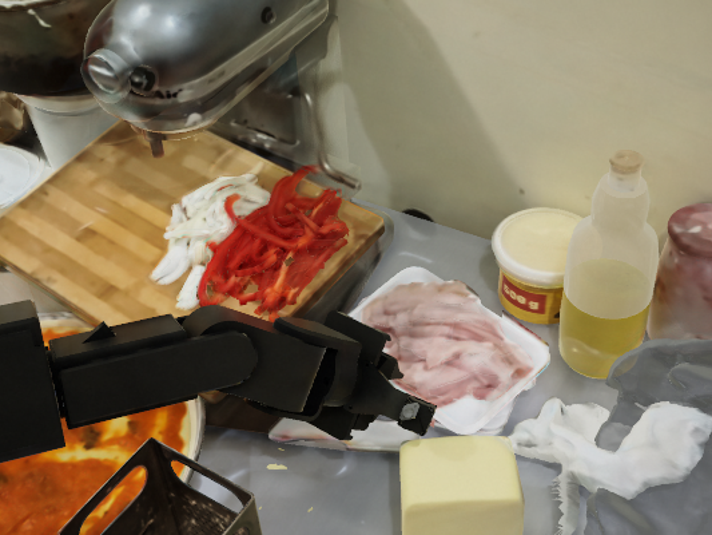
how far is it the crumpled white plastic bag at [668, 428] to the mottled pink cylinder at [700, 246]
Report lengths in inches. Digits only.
7
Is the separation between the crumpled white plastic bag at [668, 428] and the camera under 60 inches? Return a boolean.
true
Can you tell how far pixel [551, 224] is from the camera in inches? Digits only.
43
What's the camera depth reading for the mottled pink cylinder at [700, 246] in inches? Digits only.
37
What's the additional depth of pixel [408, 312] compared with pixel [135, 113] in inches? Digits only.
6
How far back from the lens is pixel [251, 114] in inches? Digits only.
42
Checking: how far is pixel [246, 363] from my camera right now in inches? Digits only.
31
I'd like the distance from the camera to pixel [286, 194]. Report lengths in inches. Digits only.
40
